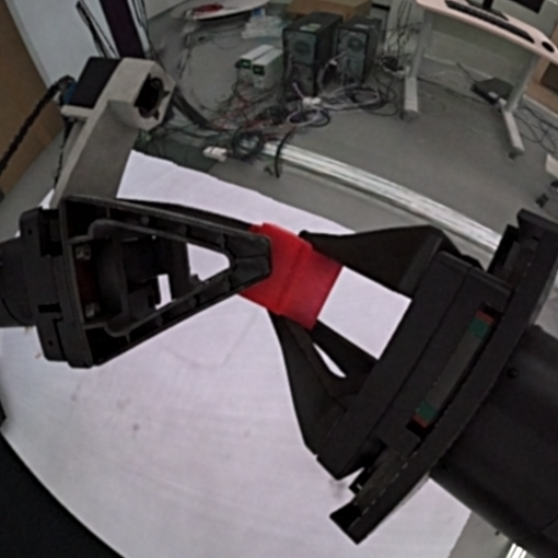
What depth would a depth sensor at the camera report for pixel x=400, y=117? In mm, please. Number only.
1343

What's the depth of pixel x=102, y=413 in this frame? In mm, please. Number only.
312

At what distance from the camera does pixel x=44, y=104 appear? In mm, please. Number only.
161

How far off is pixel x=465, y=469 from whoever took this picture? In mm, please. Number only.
55

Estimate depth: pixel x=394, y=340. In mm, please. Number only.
71

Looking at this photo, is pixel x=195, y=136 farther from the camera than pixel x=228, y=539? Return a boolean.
True

